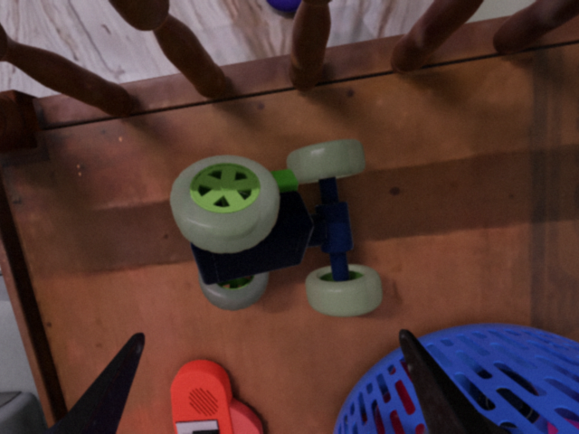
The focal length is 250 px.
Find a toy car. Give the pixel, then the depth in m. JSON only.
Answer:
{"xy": [241, 220], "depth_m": 0.149}

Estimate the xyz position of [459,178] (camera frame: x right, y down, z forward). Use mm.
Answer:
(183, -42, 291)

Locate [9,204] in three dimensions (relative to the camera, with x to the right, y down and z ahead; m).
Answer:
(-0.346, -0.015, 0.288)

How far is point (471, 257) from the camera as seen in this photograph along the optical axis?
1.000 feet

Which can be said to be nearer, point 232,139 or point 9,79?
point 232,139

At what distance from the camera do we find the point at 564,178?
0.960ft

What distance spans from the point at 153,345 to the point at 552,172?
0.506 metres

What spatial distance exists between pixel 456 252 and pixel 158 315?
1.202ft

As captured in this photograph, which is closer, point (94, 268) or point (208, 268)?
point (208, 268)

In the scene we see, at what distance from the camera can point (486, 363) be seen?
0.236m

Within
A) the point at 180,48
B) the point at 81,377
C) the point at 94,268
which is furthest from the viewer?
the point at 81,377

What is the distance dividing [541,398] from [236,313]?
27.1 centimetres

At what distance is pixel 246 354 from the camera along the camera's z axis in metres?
0.321

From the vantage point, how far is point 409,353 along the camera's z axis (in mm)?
96

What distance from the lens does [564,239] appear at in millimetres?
303

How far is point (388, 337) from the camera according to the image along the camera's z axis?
12.56 inches

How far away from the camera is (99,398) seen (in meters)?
0.070

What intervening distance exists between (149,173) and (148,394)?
0.970ft
